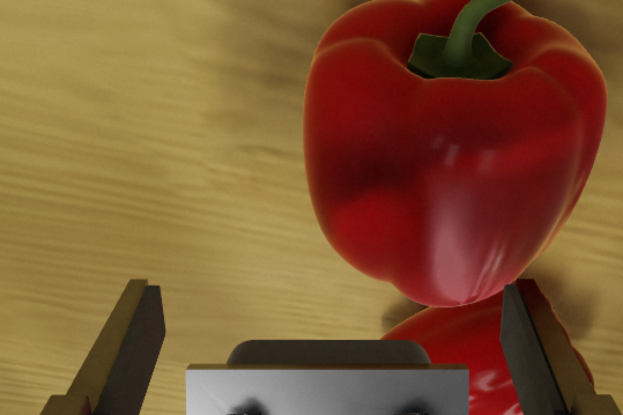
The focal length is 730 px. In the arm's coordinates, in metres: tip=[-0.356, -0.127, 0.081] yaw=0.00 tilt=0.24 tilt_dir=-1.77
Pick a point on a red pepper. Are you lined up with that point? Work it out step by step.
Red pepper: at (445, 169)
Where the gripper would land: (338, 216)
Gap right in the image: about 0.024 m
Gap up in the image: about 0.031 m
Image right, in the arm's axes = (cos(yaw), sin(yaw)) = (cos(0.00), sin(0.00)) = (1.000, 0.000)
Image up, in the arm's axes = (-sin(yaw), cos(yaw)) = (0.000, 1.000)
Move = gap right * image right + gap up * image up = 0.024 * (1.000, 0.000) + 0.031 * (0.000, 1.000) = (0.024, 0.031) m
New position = tip + move = (-0.356, -0.127) + (0.024, 0.031) = (-0.332, -0.096) m
Distance to move = sqrt(0.024^2 + 0.031^2) = 0.039 m
Lined up (within 0.02 m)? 0.039 >= 0.02, so no
